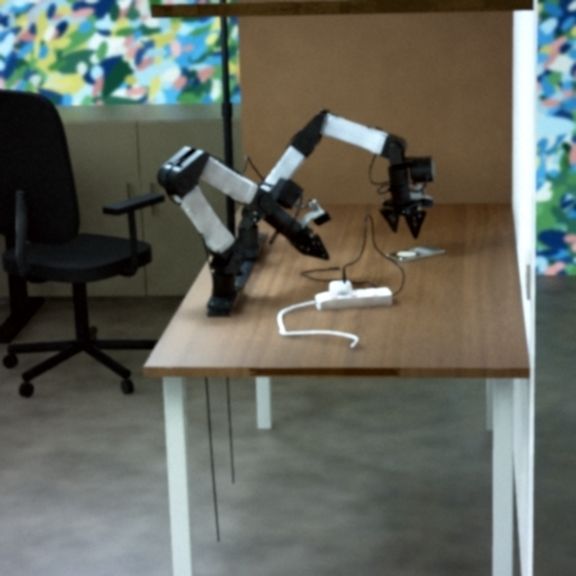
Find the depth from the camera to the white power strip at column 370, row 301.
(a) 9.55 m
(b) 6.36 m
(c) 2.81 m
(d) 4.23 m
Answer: (d)
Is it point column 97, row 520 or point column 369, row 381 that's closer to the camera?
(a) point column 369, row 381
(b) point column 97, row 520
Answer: (b)
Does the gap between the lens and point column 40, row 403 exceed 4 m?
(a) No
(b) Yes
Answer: (b)
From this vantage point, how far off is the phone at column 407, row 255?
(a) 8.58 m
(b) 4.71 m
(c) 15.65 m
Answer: (b)
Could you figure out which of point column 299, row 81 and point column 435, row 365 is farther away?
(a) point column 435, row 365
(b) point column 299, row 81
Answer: (b)
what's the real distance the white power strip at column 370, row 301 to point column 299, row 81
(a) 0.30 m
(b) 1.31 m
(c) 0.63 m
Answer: (b)
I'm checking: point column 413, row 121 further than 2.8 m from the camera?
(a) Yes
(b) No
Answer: (a)
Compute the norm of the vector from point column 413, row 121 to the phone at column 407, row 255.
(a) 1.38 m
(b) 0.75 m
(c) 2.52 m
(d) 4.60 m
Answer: (b)
